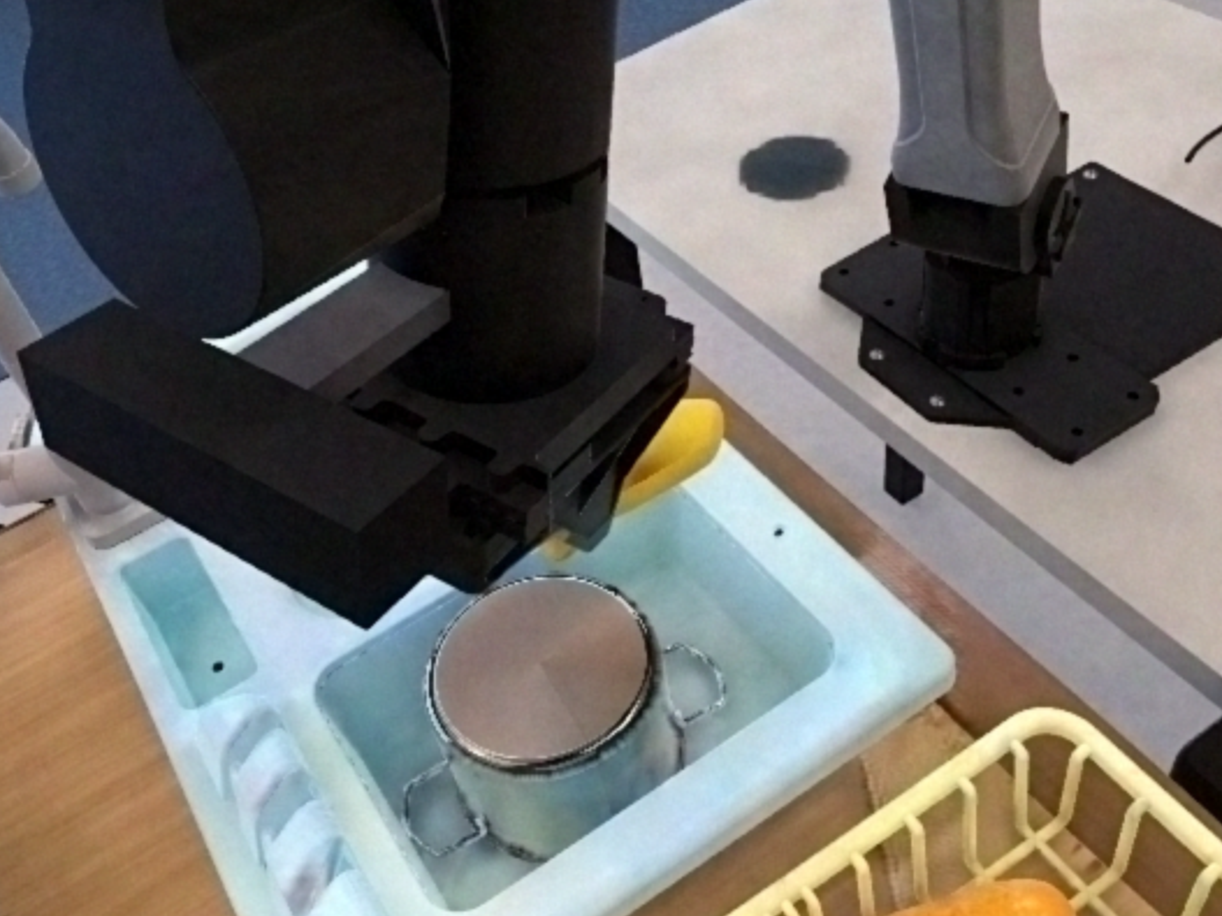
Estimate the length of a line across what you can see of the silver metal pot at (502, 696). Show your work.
Real size ~ 12.2 cm
Edge pixels: (444, 857), (635, 601)
Size in pixels = sqrt((635 - 444)**2 + (857 - 601)**2) = 319 px
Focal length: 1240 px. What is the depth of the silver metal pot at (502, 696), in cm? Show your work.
Distance from the camera = focal length * real size / size in pixels = 1240 * 12.2 / 319 = 47.4 cm
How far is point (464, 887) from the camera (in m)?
0.468
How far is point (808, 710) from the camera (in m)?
0.437
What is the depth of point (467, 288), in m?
0.272
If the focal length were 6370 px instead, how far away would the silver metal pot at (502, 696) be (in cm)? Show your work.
Distance from the camera = focal length * real size / size in pixels = 6370 * 12.2 / 319 = 243.6 cm
